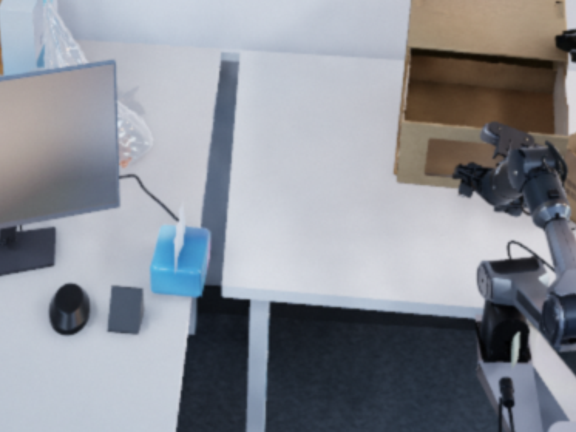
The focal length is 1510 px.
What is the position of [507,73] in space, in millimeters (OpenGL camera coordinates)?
(396, 258, -2718)

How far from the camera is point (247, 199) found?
269.9 centimetres

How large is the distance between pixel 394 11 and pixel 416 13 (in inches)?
14.28

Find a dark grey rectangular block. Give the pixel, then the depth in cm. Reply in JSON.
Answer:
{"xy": [121, 309], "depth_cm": 240.5}

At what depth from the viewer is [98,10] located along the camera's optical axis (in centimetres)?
308.1

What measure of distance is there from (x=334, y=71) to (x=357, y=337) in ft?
2.416

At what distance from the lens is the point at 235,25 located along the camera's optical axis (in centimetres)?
308.5

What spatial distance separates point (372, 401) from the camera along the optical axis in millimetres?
3340

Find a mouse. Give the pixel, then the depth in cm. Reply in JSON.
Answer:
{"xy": [71, 303], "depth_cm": 240.4}

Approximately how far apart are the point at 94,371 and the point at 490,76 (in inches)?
36.06

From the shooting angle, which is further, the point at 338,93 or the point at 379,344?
the point at 379,344

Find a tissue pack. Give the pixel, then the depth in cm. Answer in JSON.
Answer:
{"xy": [175, 247], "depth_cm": 241.8}

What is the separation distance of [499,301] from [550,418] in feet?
0.722

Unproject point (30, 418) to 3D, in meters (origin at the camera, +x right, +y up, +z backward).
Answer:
(-0.385, -0.303, -2.248)

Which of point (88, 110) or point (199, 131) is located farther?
point (199, 131)

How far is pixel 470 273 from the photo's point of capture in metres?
2.558

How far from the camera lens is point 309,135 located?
112.97 inches

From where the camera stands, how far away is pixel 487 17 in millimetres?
2683

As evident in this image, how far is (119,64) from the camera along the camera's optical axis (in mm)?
3044

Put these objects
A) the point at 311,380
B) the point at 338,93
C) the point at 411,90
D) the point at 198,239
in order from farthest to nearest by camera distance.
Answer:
the point at 311,380 > the point at 338,93 > the point at 411,90 > the point at 198,239
